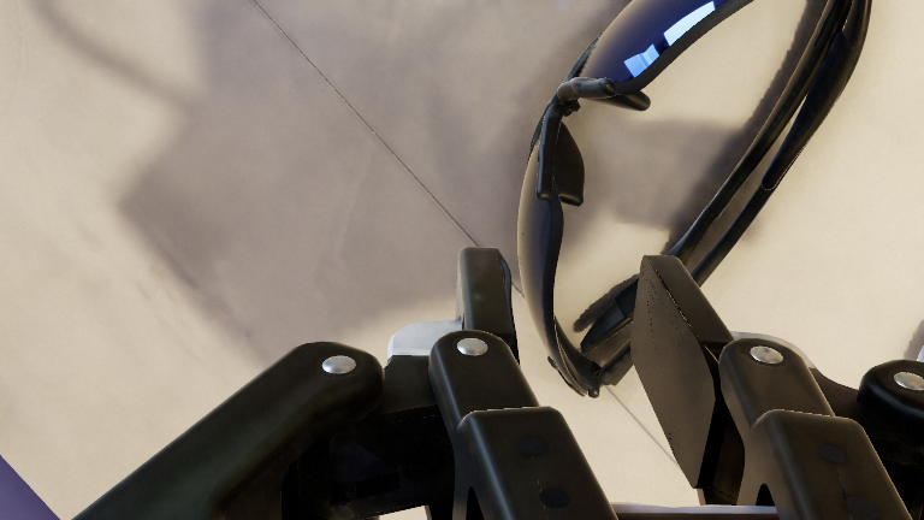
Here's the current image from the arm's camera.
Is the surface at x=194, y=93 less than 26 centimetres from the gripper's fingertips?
yes

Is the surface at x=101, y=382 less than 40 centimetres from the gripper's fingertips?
yes

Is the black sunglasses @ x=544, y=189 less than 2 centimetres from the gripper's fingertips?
no

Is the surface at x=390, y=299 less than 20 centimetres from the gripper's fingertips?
yes

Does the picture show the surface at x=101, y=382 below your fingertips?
yes

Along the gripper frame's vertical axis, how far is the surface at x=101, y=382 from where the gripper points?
9.8 centimetres down

